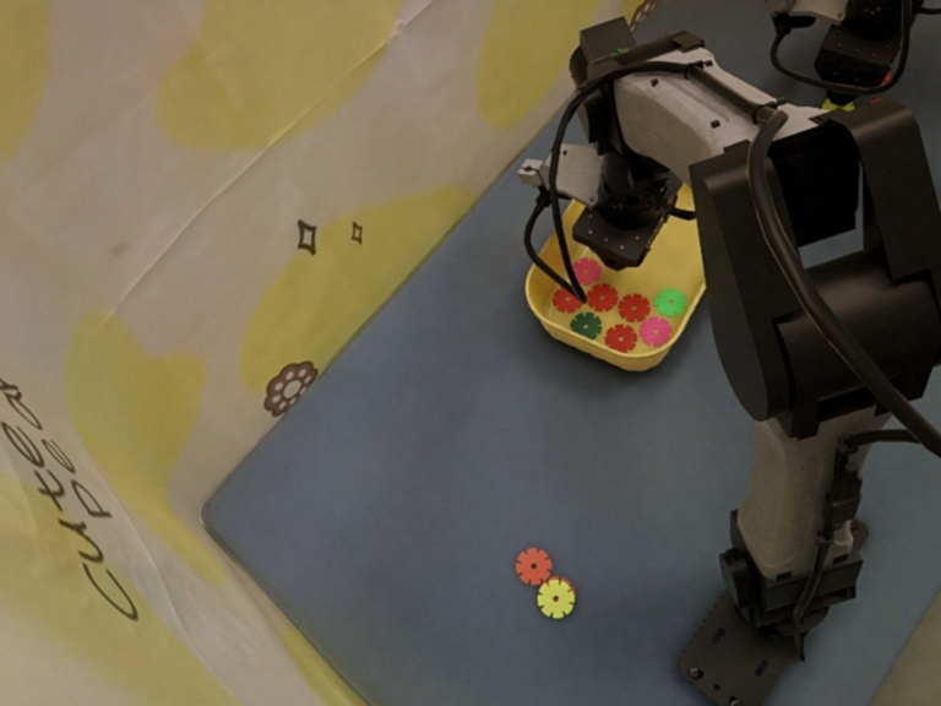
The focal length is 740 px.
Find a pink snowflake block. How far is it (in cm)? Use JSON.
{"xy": [651, 336], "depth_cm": 76.3}
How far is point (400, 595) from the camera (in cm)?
71.1
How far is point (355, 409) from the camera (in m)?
0.797
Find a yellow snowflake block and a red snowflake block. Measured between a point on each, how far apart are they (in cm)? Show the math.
Yellow snowflake block: at (549, 591), depth ~ 68.2 cm
Red snowflake block: at (542, 574), depth ~ 69.1 cm
Difference across the image ~ 1.4 cm
Depth difference = 69.1 - 68.2 = 0.9 cm
Distance = sqrt(difference across the image**2 + depth difference**2) = sqrt(1.4**2 + 0.9**2) = 1.7 cm
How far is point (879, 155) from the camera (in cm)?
31.3
